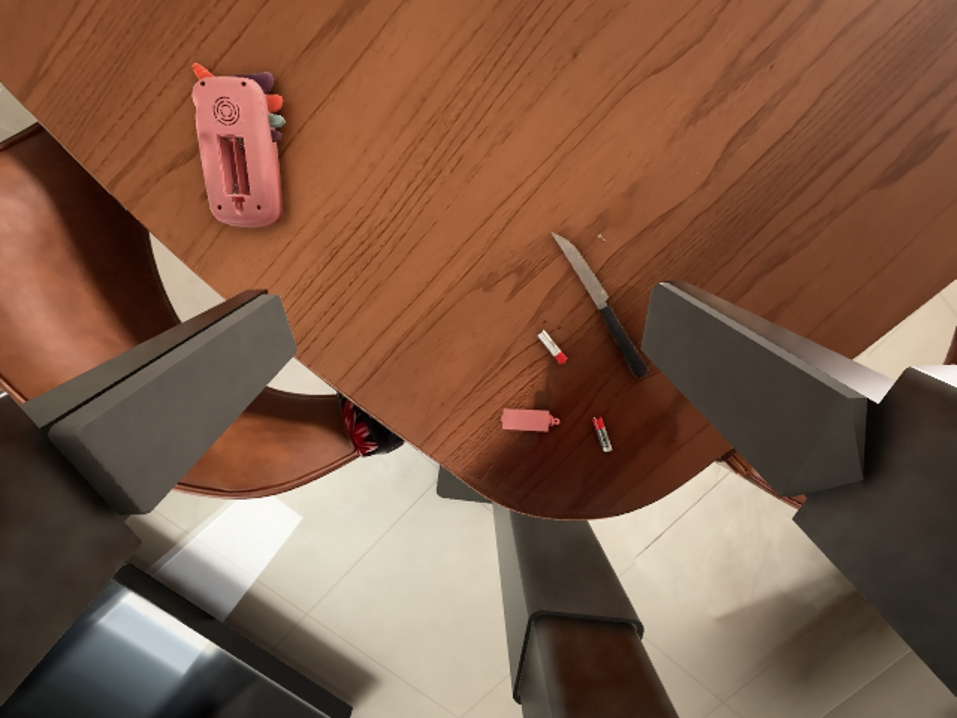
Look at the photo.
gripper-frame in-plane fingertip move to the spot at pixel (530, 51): right by 2.5 inches; up by 5.0 inches
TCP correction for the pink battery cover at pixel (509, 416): right by 1.8 inches; down by 8.9 inches
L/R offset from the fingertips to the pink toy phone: left by 9.0 inches
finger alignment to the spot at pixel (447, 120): left by 0.7 inches; up by 2.8 inches
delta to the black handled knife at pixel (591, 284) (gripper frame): right by 5.3 inches; down by 3.2 inches; forward by 11.1 inches
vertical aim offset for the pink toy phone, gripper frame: up by 1.5 inches
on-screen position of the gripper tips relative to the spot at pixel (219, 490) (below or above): above
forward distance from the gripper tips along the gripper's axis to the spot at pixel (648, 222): 12.1 inches
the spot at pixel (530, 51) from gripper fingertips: 15.3 inches
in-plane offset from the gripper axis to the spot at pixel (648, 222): right by 7.7 inches; down by 0.9 inches
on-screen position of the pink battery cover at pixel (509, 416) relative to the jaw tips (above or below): below
